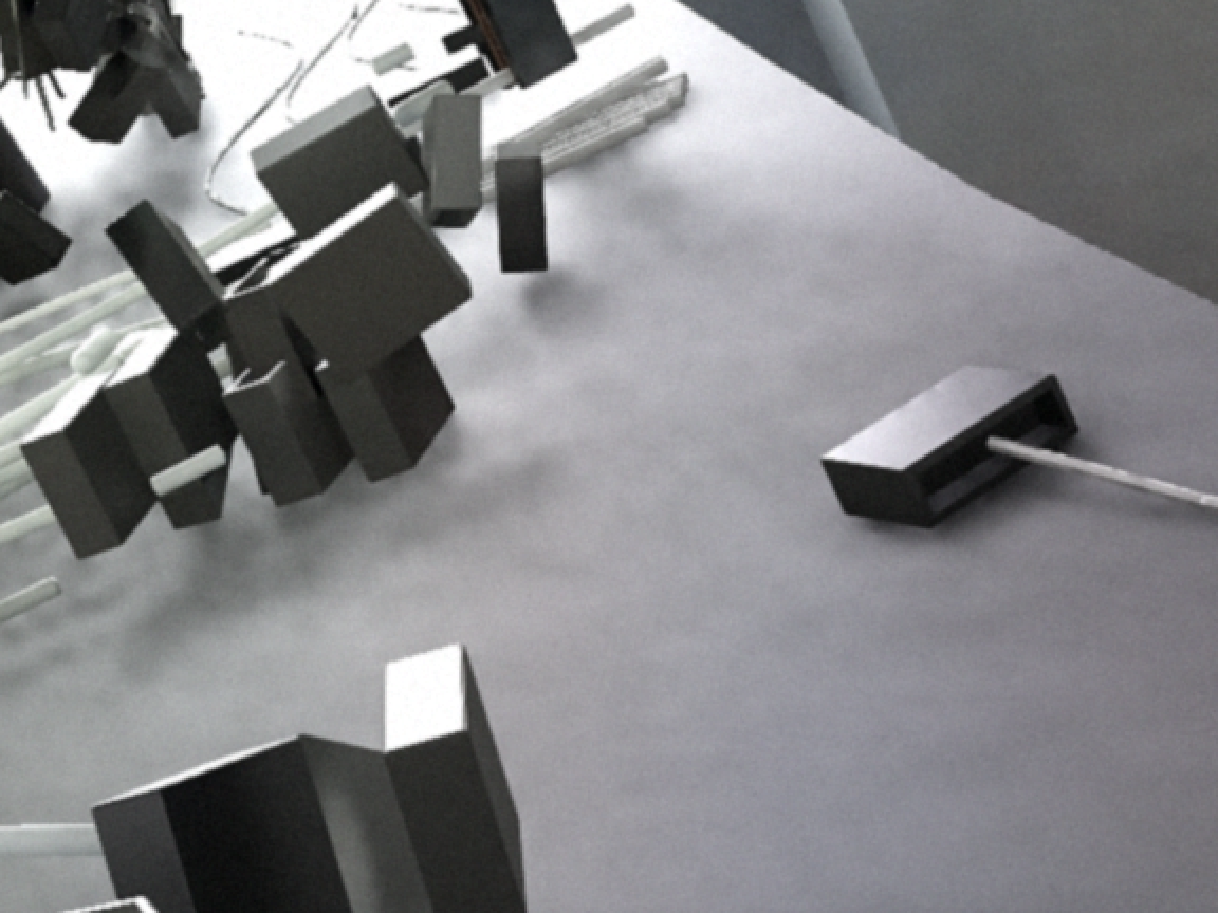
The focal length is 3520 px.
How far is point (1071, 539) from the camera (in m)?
0.48
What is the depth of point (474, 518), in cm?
61.3
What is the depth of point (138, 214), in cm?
65.4
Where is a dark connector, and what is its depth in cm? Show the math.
Position in the image: (931, 438)
Edge pixels: (843, 513), (1056, 378)
Size in the image = sqrt((1056 - 843)**2 + (513 - 378)**2) = 252 px
True size ~ 3.8 cm
Distance from the camera = focal length * true size / size in the image = 3520 * 3.8 / 252 = 53.1 cm
